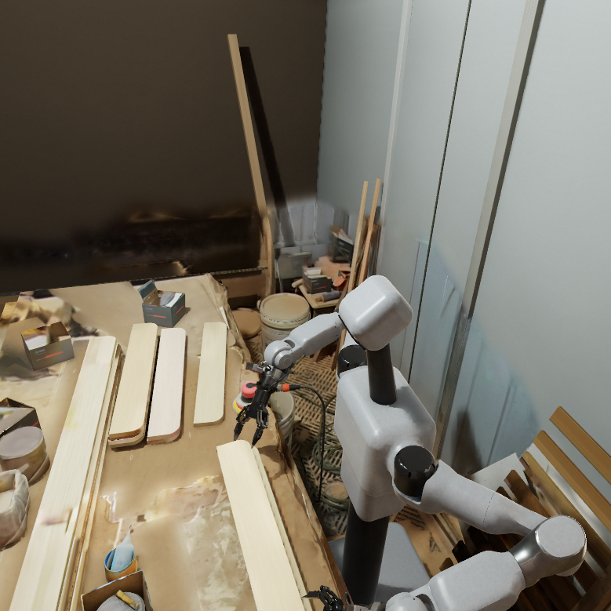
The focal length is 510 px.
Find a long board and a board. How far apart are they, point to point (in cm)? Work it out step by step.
Long board: pixel (74, 608), depth ≈ 121.4 cm
Board: pixel (131, 392), depth ≈ 177.8 cm
Gap in the image plane ≈ 39.0 cm
Depth gap = 177.8 − 121.4 = 56.4 cm
Distance = √(gap in the image plane² + depth gap²) = √(39.0² + 56.4²) = 68.6 cm
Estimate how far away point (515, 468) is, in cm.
199.3
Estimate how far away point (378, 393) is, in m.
1.33
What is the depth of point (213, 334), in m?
2.21
